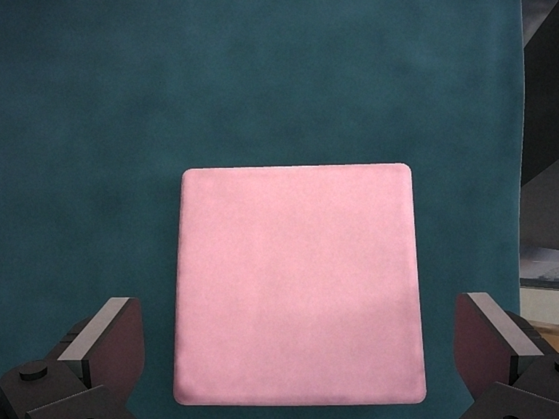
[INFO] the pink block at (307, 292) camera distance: 15.4 cm.
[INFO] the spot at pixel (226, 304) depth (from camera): 15.4 cm.
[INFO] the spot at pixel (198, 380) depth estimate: 14.9 cm.
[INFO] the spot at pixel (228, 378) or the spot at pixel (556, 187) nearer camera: The spot at pixel (228, 378).
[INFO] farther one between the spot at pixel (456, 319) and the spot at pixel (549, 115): The spot at pixel (549, 115).
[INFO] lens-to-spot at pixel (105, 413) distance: 8.2 cm.
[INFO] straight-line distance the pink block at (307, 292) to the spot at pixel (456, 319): 4.1 cm.
